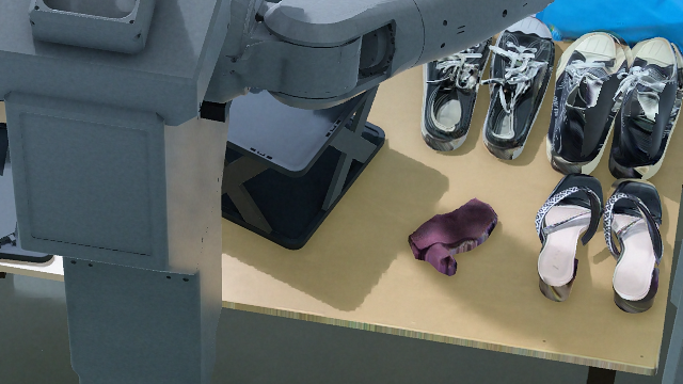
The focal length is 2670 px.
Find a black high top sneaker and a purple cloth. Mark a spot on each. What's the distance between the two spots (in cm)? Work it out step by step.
Black high top sneaker: pixel (580, 110), depth ≈ 391.2 cm
Purple cloth: pixel (437, 230), depth ≈ 390.6 cm
Gap in the image plane ≈ 27.4 cm
Depth gap = 391.2 - 390.6 = 0.6 cm
Total distance = √(gap in the image plane² + depth gap²) = √(27.4² + 0.6²) = 27.4 cm
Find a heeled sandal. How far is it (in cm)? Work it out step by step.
Location: (640, 243)
Opposite edges: (607, 246), (662, 244)
Apparent size = √((662 - 607)² + (246 - 244)²) = 55 px
Physical size ≈ 8.0 cm
Depth = focal length × physical size / apparent size = 2670 × 8.0 / 55 = 388.4 cm
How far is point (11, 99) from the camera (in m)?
3.016
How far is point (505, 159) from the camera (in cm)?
401.9
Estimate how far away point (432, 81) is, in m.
4.060
